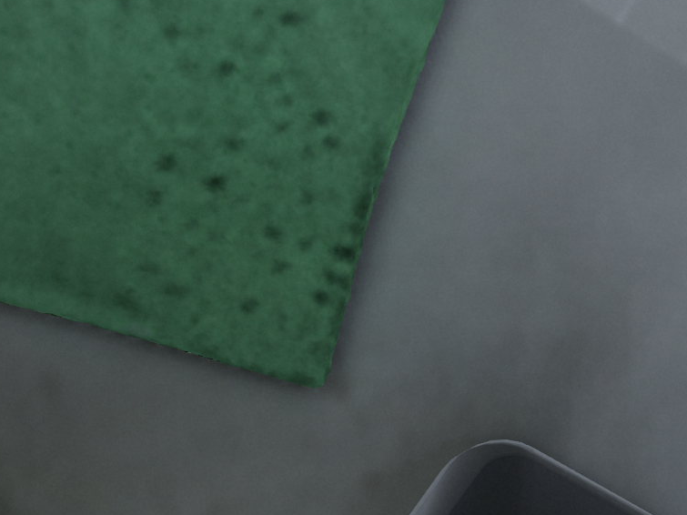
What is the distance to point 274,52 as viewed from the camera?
0.164 meters

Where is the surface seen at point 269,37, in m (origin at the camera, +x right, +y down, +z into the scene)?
(-0.011, -0.032, 0.163)

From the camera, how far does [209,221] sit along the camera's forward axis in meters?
0.175

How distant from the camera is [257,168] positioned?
0.562 feet

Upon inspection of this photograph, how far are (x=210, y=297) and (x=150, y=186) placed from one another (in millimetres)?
21

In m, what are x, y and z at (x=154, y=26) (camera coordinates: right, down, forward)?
(-0.028, -0.034, 0.163)

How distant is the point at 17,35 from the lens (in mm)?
164

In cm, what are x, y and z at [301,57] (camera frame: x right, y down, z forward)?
(-0.6, -2.9, 16.4)

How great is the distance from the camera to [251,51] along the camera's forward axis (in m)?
0.164

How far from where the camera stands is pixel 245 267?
0.178 metres

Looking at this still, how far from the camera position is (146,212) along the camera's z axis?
0.175 metres

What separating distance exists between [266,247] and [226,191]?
1.1 cm

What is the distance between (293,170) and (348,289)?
0.074 feet

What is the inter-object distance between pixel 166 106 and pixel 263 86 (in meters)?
0.015

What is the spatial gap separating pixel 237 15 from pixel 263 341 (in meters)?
0.054

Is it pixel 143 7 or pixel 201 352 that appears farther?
pixel 201 352

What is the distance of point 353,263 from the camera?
17.8cm

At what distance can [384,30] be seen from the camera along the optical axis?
0.162 metres

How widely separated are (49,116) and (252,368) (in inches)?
2.06
